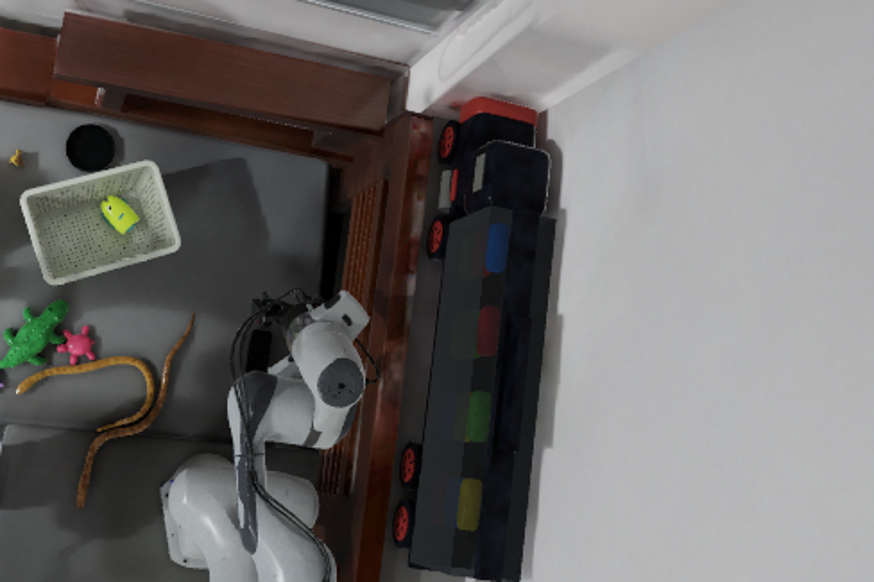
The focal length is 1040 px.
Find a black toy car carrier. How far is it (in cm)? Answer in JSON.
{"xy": [482, 310], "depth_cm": 166.8}
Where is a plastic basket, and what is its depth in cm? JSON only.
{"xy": [147, 174], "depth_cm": 201.5}
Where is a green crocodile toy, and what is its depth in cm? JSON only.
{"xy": [36, 333], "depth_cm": 198.3}
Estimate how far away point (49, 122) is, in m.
2.077
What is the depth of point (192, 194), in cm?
214.1
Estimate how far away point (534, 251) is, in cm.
168.9
